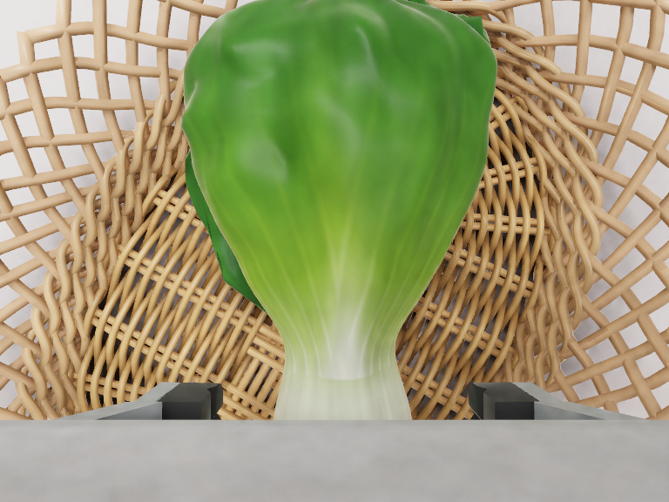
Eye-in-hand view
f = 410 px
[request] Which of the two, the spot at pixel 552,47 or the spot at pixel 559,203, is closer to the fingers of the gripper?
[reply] spot at pixel 559,203
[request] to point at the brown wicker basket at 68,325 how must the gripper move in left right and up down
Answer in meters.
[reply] left 0.11, up 0.01
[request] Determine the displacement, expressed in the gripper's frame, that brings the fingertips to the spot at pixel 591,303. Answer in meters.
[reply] right 0.09, up 0.02, forward 0.05
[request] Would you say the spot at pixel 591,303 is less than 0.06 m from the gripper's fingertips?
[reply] No.
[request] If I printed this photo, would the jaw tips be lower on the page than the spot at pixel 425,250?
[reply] Yes.
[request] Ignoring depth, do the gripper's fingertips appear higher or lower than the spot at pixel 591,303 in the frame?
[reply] Lower.
